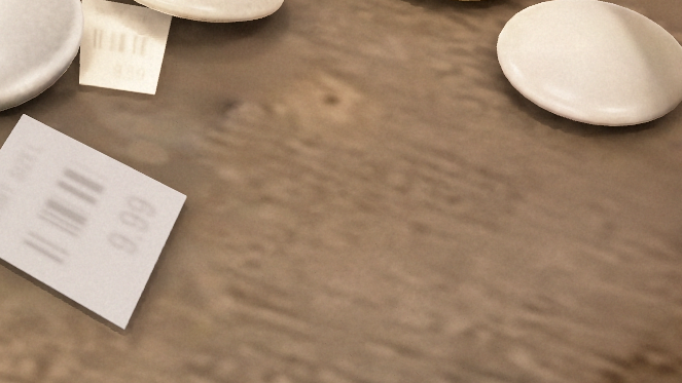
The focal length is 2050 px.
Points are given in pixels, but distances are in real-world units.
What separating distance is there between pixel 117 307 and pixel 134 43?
79 millimetres

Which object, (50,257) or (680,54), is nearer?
(50,257)

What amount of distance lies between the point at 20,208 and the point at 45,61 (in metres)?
0.038

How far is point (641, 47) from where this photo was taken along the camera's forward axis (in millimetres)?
437

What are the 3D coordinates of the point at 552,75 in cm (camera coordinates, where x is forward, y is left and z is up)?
(42.8, -4.4, 2.4)

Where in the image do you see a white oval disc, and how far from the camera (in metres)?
(558, 48), 0.433 metres

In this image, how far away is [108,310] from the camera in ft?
1.218

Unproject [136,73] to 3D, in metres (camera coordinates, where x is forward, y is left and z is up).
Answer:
(0.423, 0.042, 0.024)

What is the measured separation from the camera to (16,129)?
40.5 centimetres

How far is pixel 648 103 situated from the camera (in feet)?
1.401

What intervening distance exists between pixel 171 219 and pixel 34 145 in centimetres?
3.3

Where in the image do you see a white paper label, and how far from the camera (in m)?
(57, 217), 0.388 m

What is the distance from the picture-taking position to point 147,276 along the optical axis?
1.243 feet

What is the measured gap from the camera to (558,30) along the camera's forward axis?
438 mm

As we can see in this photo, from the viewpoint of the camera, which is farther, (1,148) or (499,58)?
(499,58)

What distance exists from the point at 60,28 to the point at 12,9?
1.0 cm

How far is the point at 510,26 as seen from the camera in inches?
17.41

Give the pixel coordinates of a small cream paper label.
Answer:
(109, 59)

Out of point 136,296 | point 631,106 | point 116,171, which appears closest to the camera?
point 136,296

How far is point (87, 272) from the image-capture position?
37.8 centimetres
